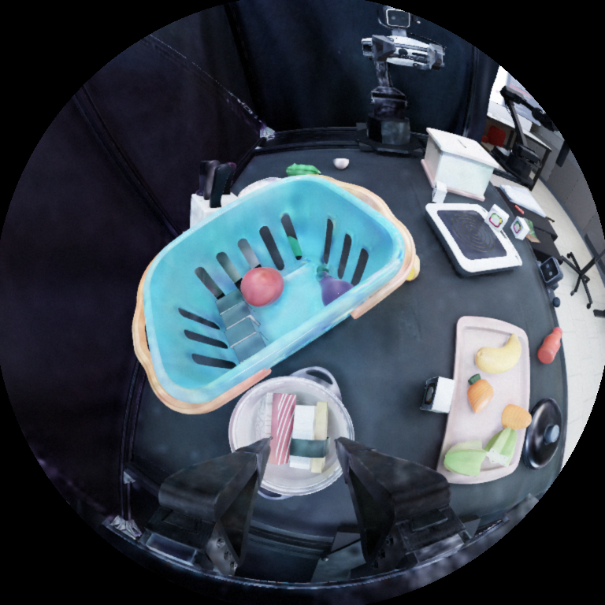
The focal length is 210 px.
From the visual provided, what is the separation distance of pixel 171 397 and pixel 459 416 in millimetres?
306

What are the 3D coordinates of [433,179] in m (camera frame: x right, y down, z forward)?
(0.306, -0.287, 0.372)

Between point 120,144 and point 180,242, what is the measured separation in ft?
0.671

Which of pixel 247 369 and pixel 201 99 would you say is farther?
pixel 201 99

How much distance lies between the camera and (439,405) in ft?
0.559

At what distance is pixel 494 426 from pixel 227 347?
387 mm

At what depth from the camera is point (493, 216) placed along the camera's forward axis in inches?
9.78

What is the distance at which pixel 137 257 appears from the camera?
27.3 centimetres

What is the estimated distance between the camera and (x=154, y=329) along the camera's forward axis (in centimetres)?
15.8

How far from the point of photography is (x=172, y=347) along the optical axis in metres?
0.168

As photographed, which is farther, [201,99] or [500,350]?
[201,99]

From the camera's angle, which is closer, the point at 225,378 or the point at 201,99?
the point at 225,378

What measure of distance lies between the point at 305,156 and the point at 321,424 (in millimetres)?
623

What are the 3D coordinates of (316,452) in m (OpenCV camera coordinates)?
(0.013, 0.142, 0.167)

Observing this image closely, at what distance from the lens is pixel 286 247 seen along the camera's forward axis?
29.1 cm

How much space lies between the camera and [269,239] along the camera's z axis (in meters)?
0.361

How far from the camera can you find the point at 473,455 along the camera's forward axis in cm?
12.7

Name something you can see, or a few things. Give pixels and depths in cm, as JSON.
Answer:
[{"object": "orange toy carrot", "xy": [482, 389], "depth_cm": 16.7}, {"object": "red tomato toy", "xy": [258, 288], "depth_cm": 25.9}, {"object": "teal basket", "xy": [175, 265], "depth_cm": 21.9}, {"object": "white toy cooker", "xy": [466, 253], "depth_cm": 25.1}, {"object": "toy omelette sushi", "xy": [312, 443], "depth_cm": 17.1}, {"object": "yellow banana toy", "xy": [489, 358], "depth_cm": 18.1}]
